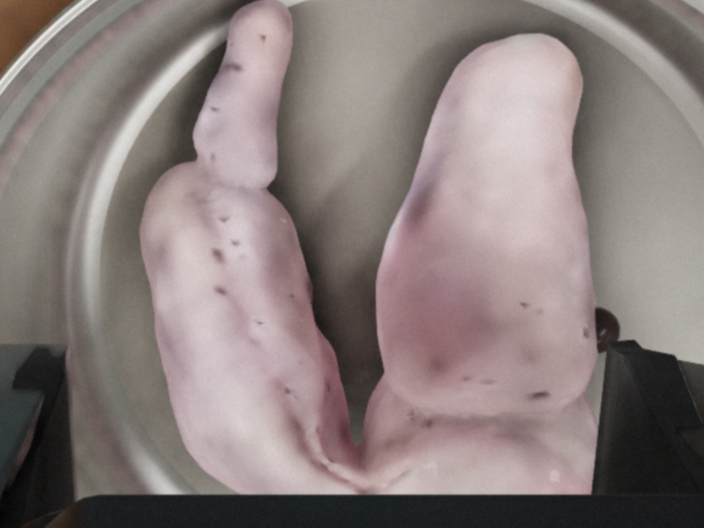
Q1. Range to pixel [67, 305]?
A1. 6.7 inches

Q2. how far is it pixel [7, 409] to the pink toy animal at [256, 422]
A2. 2.8 inches

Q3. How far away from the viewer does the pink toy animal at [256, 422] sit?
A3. 6.0 inches

